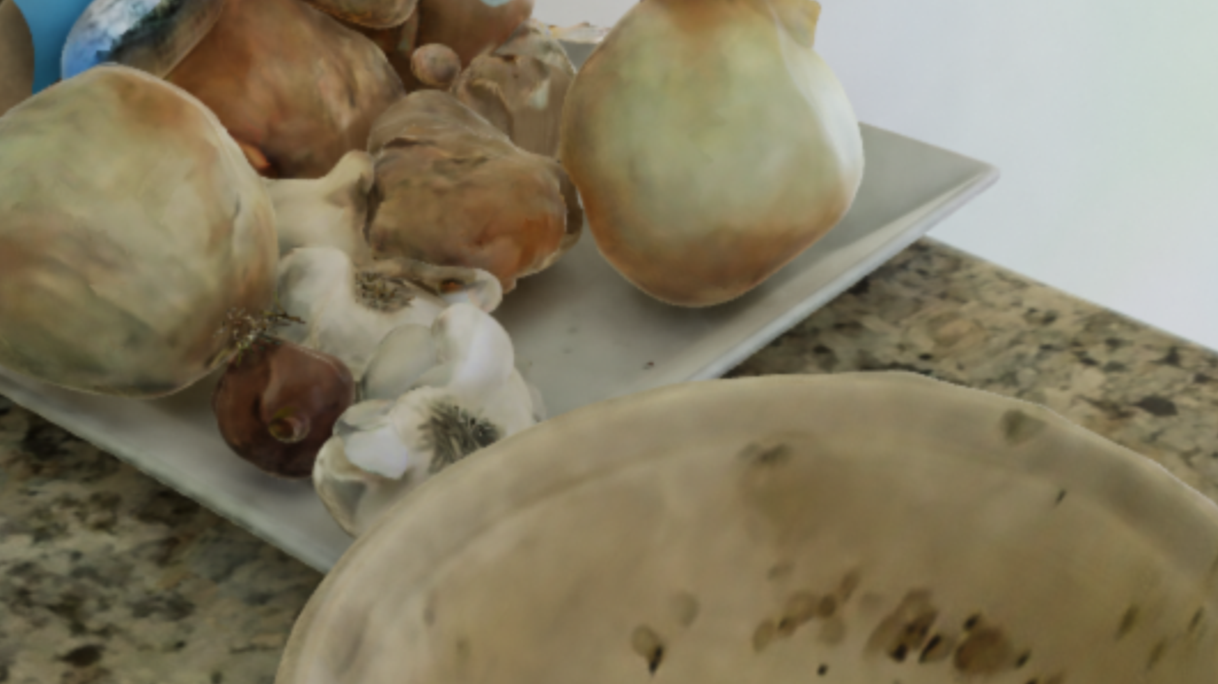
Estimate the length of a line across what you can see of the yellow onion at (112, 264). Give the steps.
Physical size: about 8.9 cm
Opposite edges: (29, 98), (176, 392)
Size in pixels = sqrt((176 - 29)^2 + (392 - 98)^2) = 329 px
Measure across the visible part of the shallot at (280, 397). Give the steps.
Physical size: about 3.5 cm
Opposite edges: (245, 460), (311, 346)
Size in pixels = sqrt((311 - 245)^2 + (460 - 346)^2) = 132 px
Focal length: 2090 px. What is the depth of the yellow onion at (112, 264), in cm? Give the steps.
Distance from the camera = focal length * physical size / size in pixels = 2090 * 8.9 / 329 = 56.5 cm
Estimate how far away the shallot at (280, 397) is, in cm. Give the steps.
Distance from the camera = focal length * physical size / size in pixels = 2090 * 3.5 / 132 = 55.4 cm
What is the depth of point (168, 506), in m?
0.575
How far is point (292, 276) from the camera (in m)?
0.580
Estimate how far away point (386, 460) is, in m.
0.497
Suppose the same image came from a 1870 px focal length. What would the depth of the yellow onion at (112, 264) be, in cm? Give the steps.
Distance from the camera = focal length * physical size / size in pixels = 1870 * 8.9 / 329 = 50.6 cm
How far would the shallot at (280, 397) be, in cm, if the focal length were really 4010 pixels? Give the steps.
Distance from the camera = focal length * physical size / size in pixels = 4010 * 3.5 / 132 = 106.3 cm
